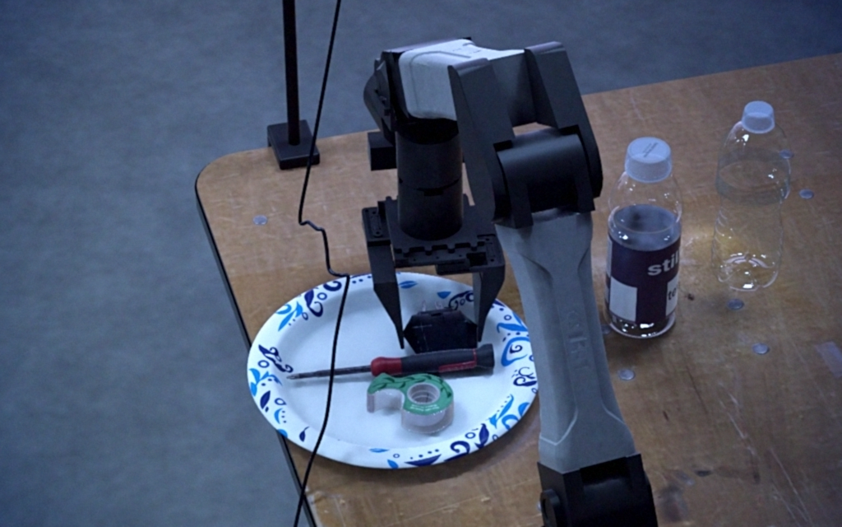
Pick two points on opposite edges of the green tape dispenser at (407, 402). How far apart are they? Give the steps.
Physical span ≈ 7.6 cm
Opposite edges: (366, 402), (453, 404)
Span in pixels = √((453 − 366)² + (404 − 402)²) = 87 px
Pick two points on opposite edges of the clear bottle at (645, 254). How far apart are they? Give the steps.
Physical span ≈ 6.4 cm
Opposite edges: (606, 252), (679, 256)
Span in pixels = √((679 − 606)² + (256 − 252)²) = 73 px
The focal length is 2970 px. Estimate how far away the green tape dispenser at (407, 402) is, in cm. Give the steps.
Depth = focal length × physical span ÷ span in pixels = 2970 × 7.6 ÷ 87 = 259.4 cm
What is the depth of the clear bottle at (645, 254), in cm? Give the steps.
Depth = focal length × physical span ÷ span in pixels = 2970 × 6.4 ÷ 73 = 260.4 cm
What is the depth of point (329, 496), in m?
2.500
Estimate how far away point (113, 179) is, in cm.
403.0
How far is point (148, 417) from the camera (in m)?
3.664
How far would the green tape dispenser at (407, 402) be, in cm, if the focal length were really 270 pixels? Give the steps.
Depth = focal length × physical span ÷ span in pixels = 270 × 7.6 ÷ 87 = 23.6 cm
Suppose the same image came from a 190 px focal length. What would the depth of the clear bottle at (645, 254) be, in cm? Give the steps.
Depth = focal length × physical span ÷ span in pixels = 190 × 6.4 ÷ 73 = 16.7 cm
